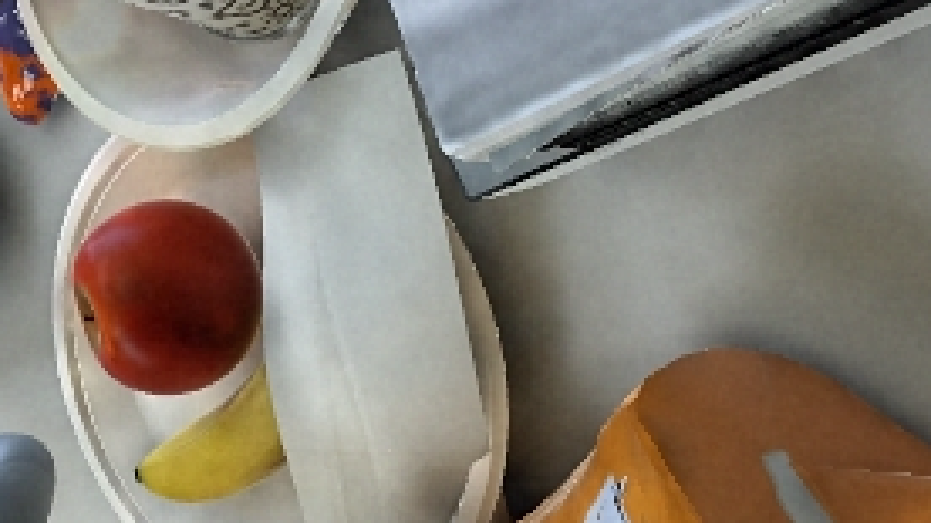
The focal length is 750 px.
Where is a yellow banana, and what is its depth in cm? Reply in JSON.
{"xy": [207, 460], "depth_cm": 30.1}
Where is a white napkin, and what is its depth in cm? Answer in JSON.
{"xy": [382, 487], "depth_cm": 26.6}
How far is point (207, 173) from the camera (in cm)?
32.0
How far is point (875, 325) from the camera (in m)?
0.214
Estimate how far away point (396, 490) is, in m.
0.264
